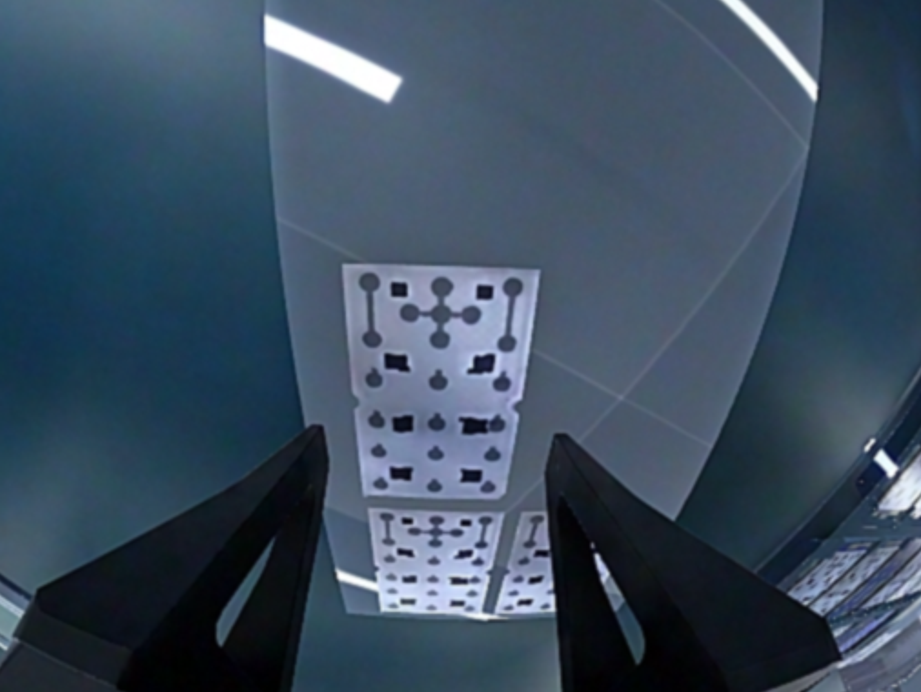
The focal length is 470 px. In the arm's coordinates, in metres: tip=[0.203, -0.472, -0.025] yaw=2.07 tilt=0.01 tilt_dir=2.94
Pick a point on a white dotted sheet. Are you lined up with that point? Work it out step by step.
White dotted sheet: at (434, 434)
Going straight down, the gripper lands at: (439, 410)
Gap right in the image ~ -0.002 m
Gap up in the image ~ -0.009 m
Image right, in the arm's axes = (cos(yaw), sin(yaw)) = (cos(2.07), sin(2.07)) = (-0.479, 0.878)
Image up, in the arm's axes = (-sin(yaw), cos(yaw)) = (-0.878, -0.479)
Move = gap right * image right + gap up * image up = -0.002 * (-0.479, 0.878) + (-0.009) * (-0.878, -0.479) = (0.009, 0.003) m
Goal = tip + move = (0.203, -0.472) + (0.009, 0.003) = (0.212, -0.469) m
Distance to move = sqrt(0.009**2 + 0.003**2) = 0.009 m
Lined up (within 0.02 m)? 0.009 < 0.02, so yes
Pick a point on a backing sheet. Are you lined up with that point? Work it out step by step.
Backing sheet: at (698, 97)
Going straight down, the gripper lands at: (439, 410)
Gap right in the image ~ 0.054 m
Gap up in the image ~ 0.082 m
Image right, in the arm's axes = (cos(yaw), sin(yaw)) = (cos(2.07), sin(2.07)) = (-0.479, 0.878)
Image up, in the arm's axes = (-sin(yaw), cos(yaw)) = (-0.878, -0.479)
Move = gap right * image right + gap up * image up = 0.054 * (-0.479, 0.878) + 0.082 * (-0.878, -0.479) = (-0.098, 0.008) m
Goal = tip + move = (0.203, -0.472) + (-0.098, 0.008) = (0.105, -0.464) m
Distance to move = sqrt((-0.098)**2 + 0.008**2) = 0.098 m
Lined up (within 0.02 m)? 0.098 >= 0.02, so no
